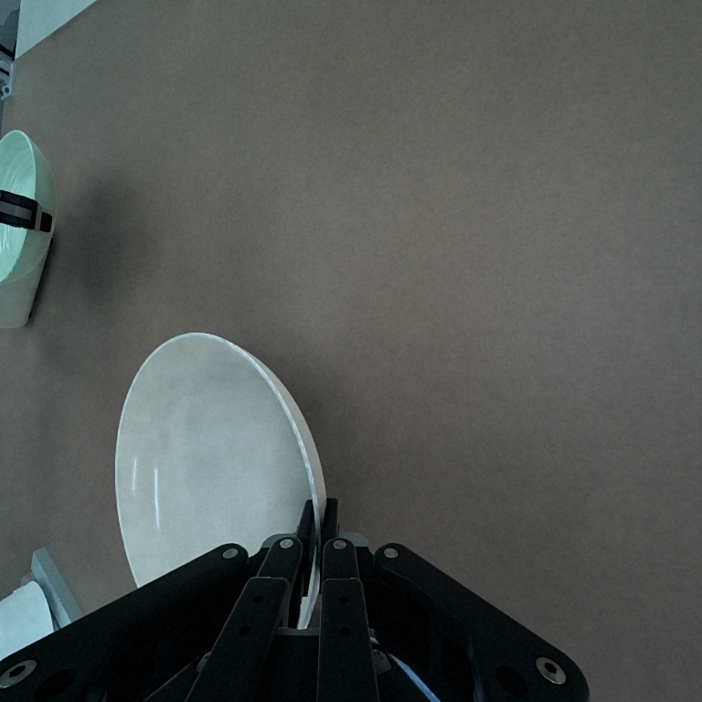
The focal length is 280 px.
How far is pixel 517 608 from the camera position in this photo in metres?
0.161

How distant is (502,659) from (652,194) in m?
0.201

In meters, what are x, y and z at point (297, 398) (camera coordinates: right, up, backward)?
(-0.046, -0.041, -0.239)

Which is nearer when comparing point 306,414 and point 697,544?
point 697,544

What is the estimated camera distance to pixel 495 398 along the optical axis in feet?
0.551

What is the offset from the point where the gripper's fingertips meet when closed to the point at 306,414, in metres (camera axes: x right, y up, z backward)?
(-0.022, 0.035, -0.088)

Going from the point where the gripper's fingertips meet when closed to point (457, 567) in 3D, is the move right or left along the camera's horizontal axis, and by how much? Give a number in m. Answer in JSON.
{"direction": "right", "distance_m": 0.083}

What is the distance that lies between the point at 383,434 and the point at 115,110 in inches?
23.22

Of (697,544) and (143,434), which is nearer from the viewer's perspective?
(697,544)

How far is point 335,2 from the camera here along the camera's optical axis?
228 mm

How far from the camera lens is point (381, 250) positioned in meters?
0.205

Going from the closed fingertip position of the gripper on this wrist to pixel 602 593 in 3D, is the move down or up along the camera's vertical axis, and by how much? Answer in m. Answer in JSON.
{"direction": "down", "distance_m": 0.037}

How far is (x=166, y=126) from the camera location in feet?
1.123

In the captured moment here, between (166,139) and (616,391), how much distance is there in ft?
1.640

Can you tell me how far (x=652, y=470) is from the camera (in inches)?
5.34

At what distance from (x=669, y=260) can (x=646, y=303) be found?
2.2cm

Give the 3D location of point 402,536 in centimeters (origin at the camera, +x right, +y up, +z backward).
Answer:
(3.6, -12.9, -19.4)

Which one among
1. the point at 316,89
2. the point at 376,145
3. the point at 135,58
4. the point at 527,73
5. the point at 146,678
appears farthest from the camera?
the point at 135,58

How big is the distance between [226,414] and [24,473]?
0.716 meters

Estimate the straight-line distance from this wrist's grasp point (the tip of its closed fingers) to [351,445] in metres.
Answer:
0.071

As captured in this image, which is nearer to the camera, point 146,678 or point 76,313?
point 146,678

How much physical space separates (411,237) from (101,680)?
224mm

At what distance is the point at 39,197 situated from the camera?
321mm

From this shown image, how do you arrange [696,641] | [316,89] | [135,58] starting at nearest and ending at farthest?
[696,641] < [316,89] < [135,58]

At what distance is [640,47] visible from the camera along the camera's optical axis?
0.140 meters

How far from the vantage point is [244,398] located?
0.613ft

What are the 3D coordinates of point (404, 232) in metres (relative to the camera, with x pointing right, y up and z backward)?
(0.038, 0.084, -0.197)
